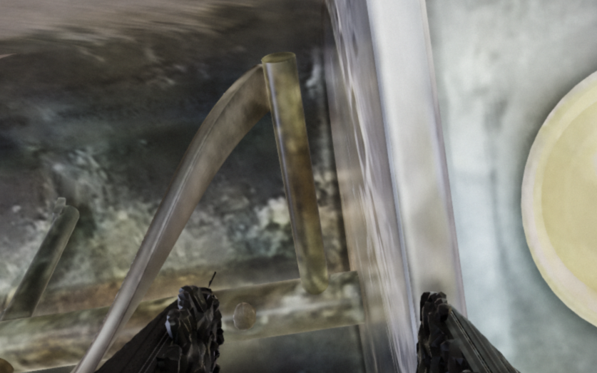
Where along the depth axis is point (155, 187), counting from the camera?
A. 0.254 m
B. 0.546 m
B. 0.546 m
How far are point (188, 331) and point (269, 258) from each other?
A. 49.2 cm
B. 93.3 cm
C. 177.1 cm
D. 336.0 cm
A. 49.2 cm
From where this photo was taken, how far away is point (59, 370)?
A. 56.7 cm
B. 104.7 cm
A. 56.7 cm
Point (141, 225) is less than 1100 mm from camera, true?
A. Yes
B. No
A. Yes
